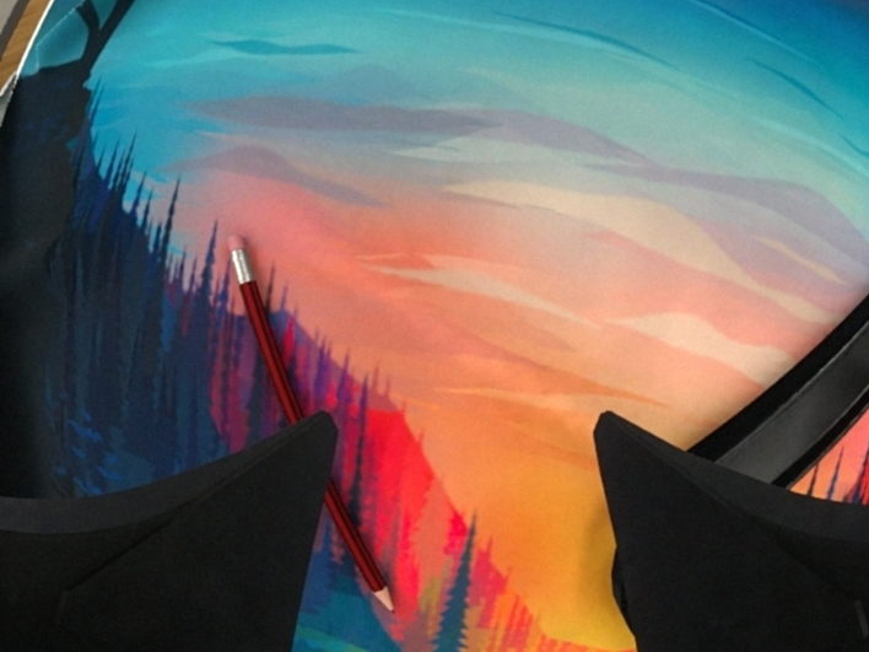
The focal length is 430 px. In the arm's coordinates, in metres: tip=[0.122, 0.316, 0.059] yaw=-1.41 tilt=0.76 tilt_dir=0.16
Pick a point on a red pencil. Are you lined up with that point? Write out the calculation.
Red pencil: at (282, 388)
Going straight down, the gripper lands at: (466, 389)
Error right in the picture ~ -0.076 m
Error up in the picture ~ -0.001 m
Picture right, in the arm's axes = (cos(yaw), sin(yaw)) = (cos(-1.41), sin(-1.41)) = (0.160, -0.987)
Picture up, in the arm's axes = (-sin(yaw), cos(yaw)) = (0.987, 0.160)
Move = error right * picture right + error up * picture up = -0.076 * (0.160, -0.987) + (-0.001) * (0.987, 0.160) = (-0.013, 0.075) m
New position = tip + move = (0.122, 0.316) + (-0.013, 0.075) = (0.109, 0.391) m
Distance to move = sqrt((-0.013)**2 + 0.075**2) = 0.076 m
Lined up (within 0.02 m)? 0.076 >= 0.02, so no
